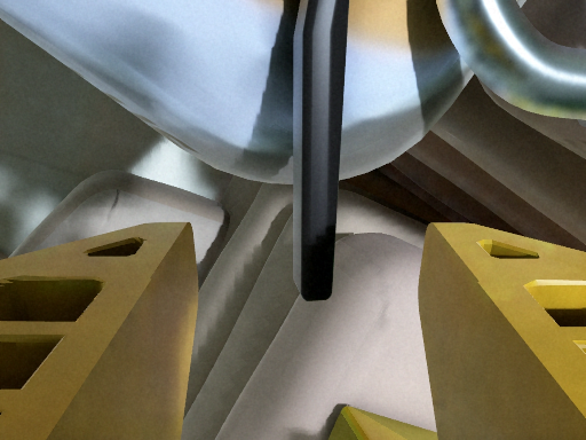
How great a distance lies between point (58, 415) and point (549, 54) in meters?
0.097

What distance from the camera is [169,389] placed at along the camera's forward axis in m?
0.078

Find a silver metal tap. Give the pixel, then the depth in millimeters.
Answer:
(316,281), 113 millimeters

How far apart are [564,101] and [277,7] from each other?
0.050 m

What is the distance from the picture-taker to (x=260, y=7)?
0.381 ft

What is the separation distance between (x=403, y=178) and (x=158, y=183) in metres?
0.268

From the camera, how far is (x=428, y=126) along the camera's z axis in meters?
0.151

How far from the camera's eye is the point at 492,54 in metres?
0.111

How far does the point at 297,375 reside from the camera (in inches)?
14.54

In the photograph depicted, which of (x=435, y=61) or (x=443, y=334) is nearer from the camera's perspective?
(x=443, y=334)

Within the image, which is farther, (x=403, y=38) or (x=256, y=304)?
(x=256, y=304)

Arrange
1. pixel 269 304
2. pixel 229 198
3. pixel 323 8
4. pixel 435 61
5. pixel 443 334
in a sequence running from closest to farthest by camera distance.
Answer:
pixel 443 334 → pixel 323 8 → pixel 435 61 → pixel 269 304 → pixel 229 198

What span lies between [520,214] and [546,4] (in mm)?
268

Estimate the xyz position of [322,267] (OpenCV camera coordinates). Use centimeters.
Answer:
(0.5, 0.8, 11.3)

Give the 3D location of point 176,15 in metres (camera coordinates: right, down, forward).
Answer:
(-0.020, -0.035, 0.117)

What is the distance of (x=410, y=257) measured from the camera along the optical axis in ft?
1.201

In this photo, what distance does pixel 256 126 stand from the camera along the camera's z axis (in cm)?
13.1

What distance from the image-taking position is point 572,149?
266 millimetres
